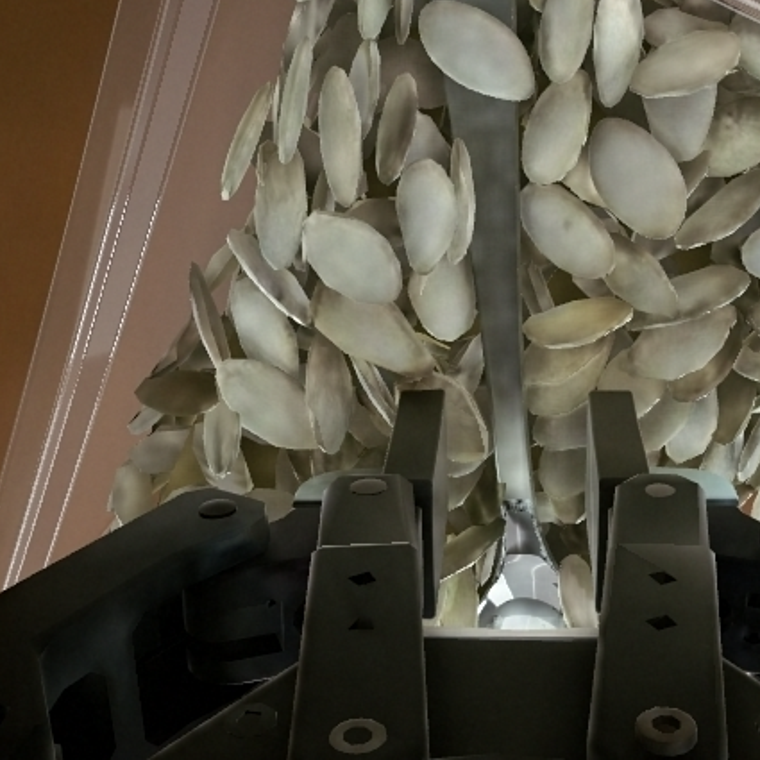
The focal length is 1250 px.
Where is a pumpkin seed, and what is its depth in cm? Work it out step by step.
Pixel: (485, 54)
Edge pixels: (420, 12), (534, 88)
Size in pixels = √((534 − 420)² + (88 − 12)²) = 137 px
True size ≈ 2.0 cm
Depth = focal length × true size ÷ size in pixels = 1250 × 2.0 ÷ 137 = 18.2 cm
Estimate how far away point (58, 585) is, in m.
0.137
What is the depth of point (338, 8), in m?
0.193
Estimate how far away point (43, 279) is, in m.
0.256
